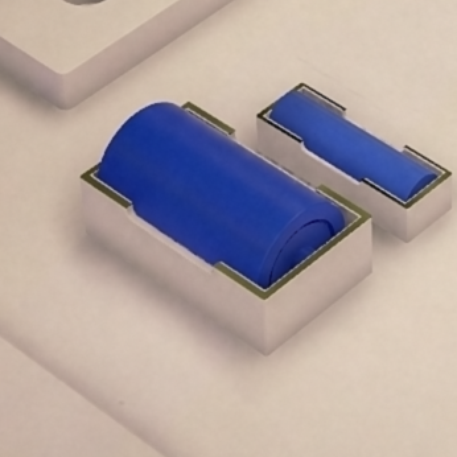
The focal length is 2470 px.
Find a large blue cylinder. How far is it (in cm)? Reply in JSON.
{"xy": [167, 161], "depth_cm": 62.1}
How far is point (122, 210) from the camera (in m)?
0.62
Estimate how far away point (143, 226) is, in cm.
62.2
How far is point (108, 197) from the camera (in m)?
0.63
